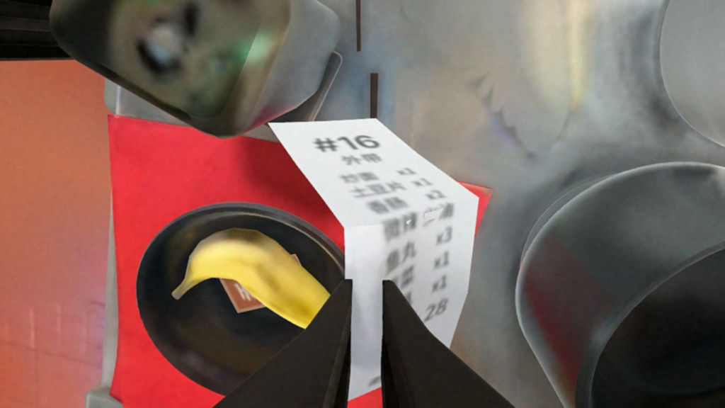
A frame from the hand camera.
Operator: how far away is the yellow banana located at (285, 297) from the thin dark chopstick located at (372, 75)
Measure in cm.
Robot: approx. 20.3 cm
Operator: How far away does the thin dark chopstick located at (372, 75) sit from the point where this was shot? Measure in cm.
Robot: approx. 31.8 cm
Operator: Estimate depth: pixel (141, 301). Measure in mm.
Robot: approx. 345 mm
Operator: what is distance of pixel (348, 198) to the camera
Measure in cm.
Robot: approx. 13.3 cm
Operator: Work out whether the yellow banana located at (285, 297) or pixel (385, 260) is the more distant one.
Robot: the yellow banana located at (285, 297)
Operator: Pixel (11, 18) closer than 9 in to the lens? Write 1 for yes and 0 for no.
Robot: 0
